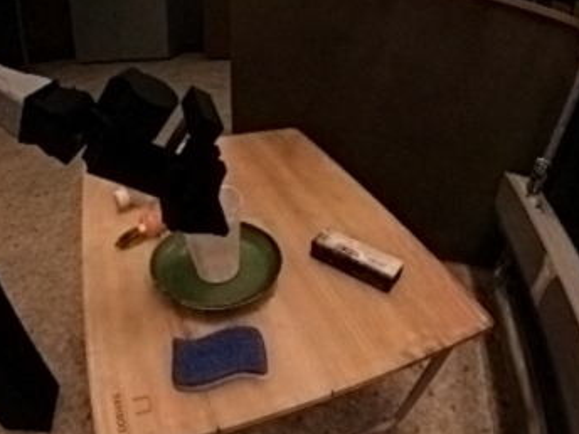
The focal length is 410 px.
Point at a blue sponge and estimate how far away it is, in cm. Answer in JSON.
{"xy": [221, 354], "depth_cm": 49.3}
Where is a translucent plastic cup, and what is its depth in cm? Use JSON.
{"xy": [214, 254], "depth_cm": 56.0}
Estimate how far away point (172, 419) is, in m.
0.440
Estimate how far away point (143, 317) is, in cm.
56.0
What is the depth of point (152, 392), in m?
0.467
